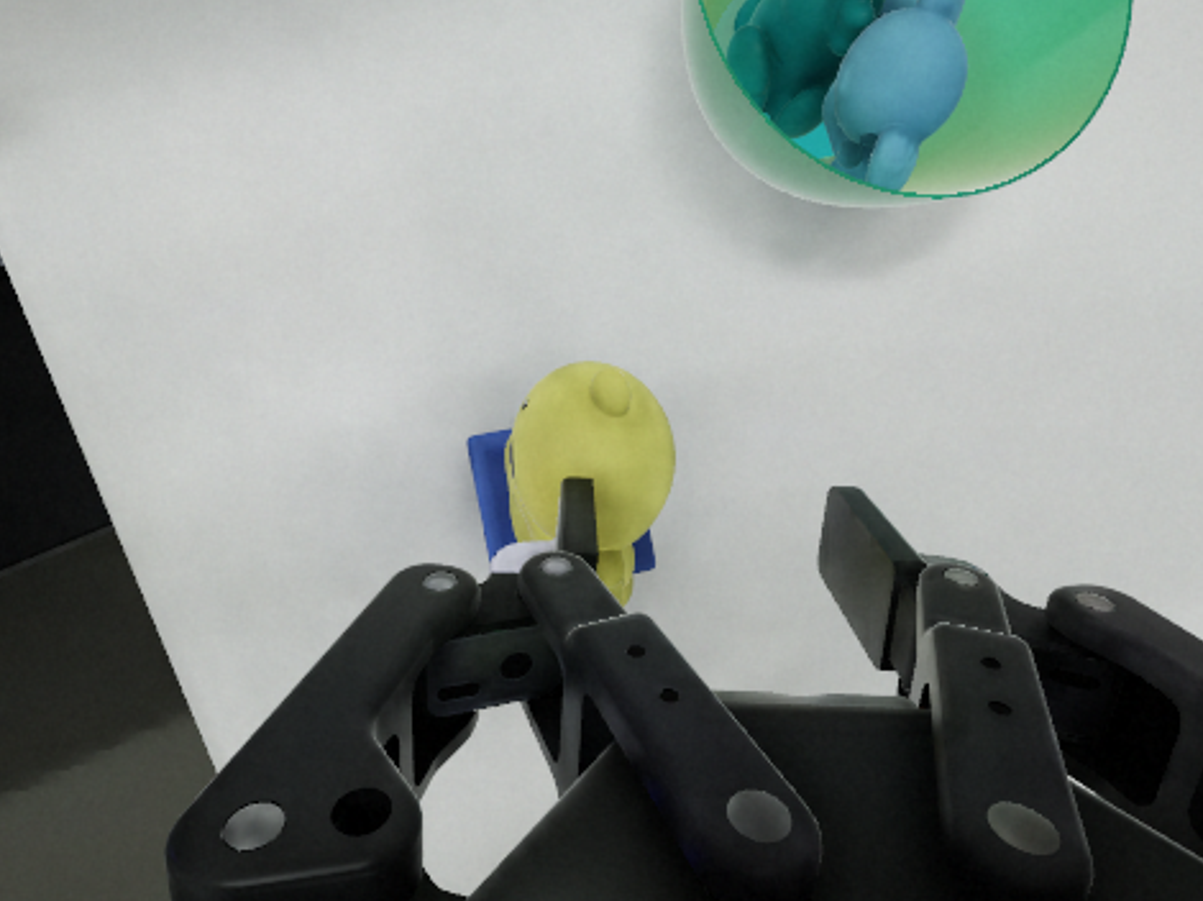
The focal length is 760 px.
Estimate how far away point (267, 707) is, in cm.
28.2
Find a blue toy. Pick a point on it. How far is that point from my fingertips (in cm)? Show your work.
Where the fingertips would meet: at (704, 512), depth ~ 17.3 cm
Blue toy: at (922, 83), depth ~ 23.4 cm
Forward = object depth - fingertip depth = 23.4 - 17.3 = 6.1 cm
Right of the fingertips ~ 7.8 cm
Down from the fingertips ~ -12.4 cm
Distance = sqrt(forward**2 + right**2 + down**2) = sqrt(6.1**2 + 7.8**2 + (-12.4)**2) = 15.9 cm
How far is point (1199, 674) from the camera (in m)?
0.102
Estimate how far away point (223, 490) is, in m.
0.283
